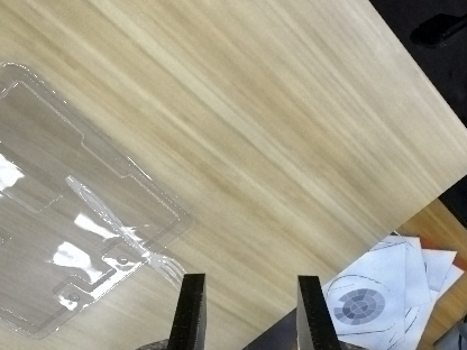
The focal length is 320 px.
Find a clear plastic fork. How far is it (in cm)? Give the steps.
Position in the image: (102, 212)
Edge pixels: (64, 179), (176, 274)
Span in pixels = √((176 - 64)² + (274 - 179)²) = 147 px
Real span ≈ 16.2 cm
Distance = focal length · real span / span in pixels = 320 · 16.2 / 147 = 35.3 cm
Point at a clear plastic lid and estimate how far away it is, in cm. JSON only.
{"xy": [10, 167], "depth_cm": 29.2}
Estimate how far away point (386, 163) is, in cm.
34.1
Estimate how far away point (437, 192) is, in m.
0.363
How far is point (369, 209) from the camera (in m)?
0.363
